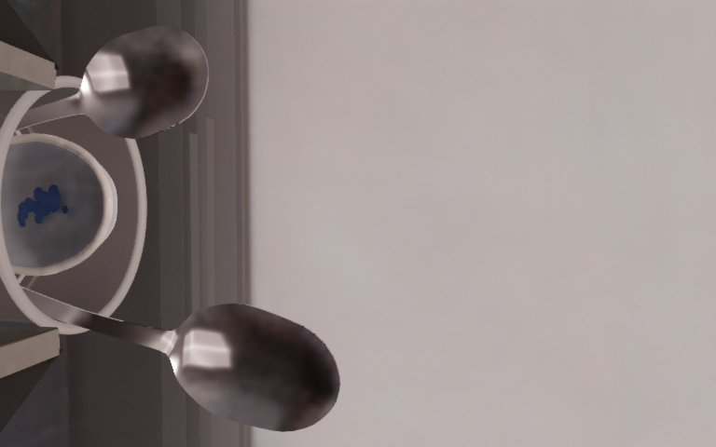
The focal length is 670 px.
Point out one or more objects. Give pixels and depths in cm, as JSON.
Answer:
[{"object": "metal spoon", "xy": [155, 82], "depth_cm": 21.0}]

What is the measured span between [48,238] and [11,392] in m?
0.078

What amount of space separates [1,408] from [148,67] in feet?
0.378

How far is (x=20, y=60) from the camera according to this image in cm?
13.8

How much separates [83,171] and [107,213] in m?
0.024

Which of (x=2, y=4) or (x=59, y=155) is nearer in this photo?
(x=2, y=4)

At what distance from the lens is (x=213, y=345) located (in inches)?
8.08

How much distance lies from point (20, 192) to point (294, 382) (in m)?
0.104

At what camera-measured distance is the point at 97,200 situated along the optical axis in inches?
7.70

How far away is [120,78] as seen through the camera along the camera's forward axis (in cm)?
21.0

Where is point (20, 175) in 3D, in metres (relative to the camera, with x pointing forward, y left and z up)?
(0.207, 0.105, 0.015)

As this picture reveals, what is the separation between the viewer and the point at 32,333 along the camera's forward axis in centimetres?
14.5

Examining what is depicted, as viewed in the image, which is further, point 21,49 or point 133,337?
point 133,337

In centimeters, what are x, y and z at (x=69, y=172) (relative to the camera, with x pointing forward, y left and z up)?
(19.9, 8.6, 1.5)

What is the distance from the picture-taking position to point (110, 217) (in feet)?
0.593

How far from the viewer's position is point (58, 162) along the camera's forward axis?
0.199m

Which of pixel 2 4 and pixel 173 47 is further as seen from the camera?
pixel 173 47

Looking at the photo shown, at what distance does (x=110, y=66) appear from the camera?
209 millimetres
